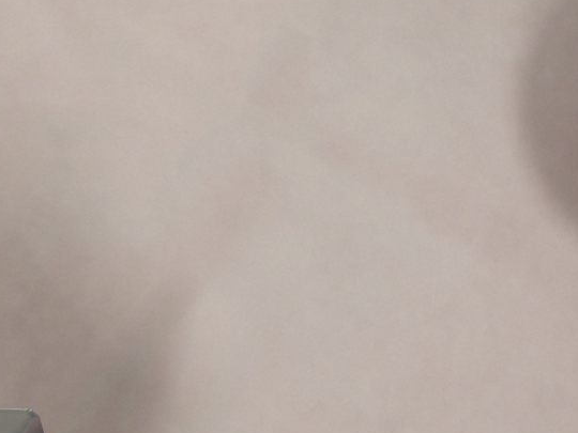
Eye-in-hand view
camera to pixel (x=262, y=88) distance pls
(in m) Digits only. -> 0.269
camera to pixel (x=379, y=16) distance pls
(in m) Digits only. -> 0.274
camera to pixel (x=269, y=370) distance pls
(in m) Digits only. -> 0.253
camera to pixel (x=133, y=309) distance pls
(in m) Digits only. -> 0.255
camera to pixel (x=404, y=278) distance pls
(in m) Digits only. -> 0.259
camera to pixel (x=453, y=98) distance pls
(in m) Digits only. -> 0.270
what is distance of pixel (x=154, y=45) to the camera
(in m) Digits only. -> 0.270
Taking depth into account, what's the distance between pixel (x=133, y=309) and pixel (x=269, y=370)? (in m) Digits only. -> 0.047
